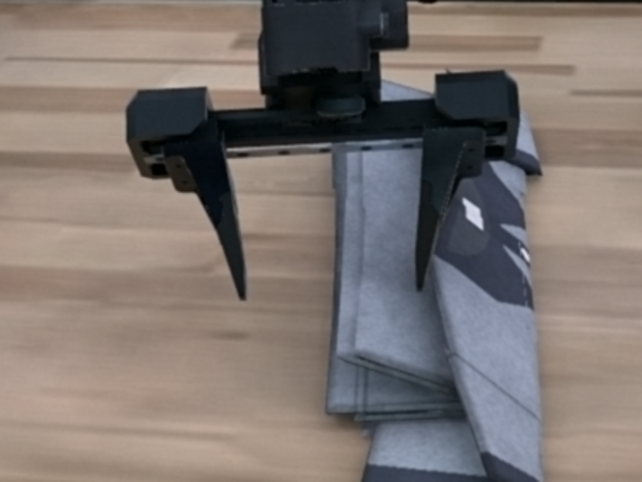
- pixel x=196, y=27 camera range: 128.5 cm
- pixel x=461, y=116 depth: 85.4 cm
- larger camera distance pixel x=519, y=268 or pixel x=12, y=125: pixel x=12, y=125
- pixel x=70, y=149 distance from viewpoint: 114.4 cm
- measured distance pixel x=519, y=268 to pixel x=165, y=197: 23.3 cm
- pixel x=614, y=138 camera depth: 109.2 cm
- range to pixel x=165, y=197: 108.0 cm
